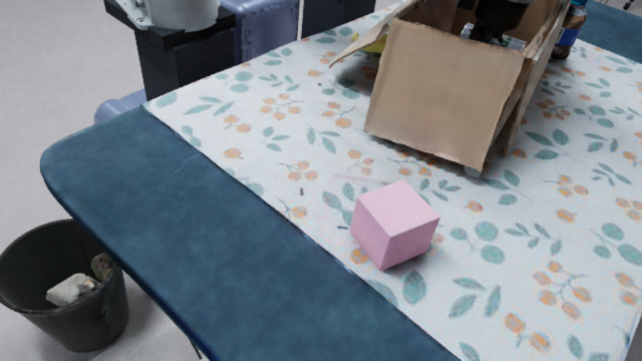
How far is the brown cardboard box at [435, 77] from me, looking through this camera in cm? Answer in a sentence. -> The brown cardboard box at [435, 77] is at a depth of 64.7 cm.
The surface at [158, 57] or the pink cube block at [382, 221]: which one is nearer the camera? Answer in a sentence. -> Depth-wise, of the surface at [158, 57] and the pink cube block at [382, 221], the nearer is the pink cube block at [382, 221].
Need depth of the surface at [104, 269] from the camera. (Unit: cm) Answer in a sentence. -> The surface at [104, 269] is at a depth of 109.1 cm.
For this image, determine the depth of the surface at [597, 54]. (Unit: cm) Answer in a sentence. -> The surface at [597, 54] has a depth from the camera of 102.3 cm.
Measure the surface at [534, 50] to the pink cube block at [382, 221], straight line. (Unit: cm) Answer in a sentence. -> The distance from the surface at [534, 50] to the pink cube block at [382, 221] is 33.6 cm.
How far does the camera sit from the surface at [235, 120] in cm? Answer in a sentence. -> The camera's distance to the surface at [235, 120] comes out to 71.1 cm.
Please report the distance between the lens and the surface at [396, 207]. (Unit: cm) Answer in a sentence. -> The range from the camera to the surface at [396, 207] is 52.1 cm.
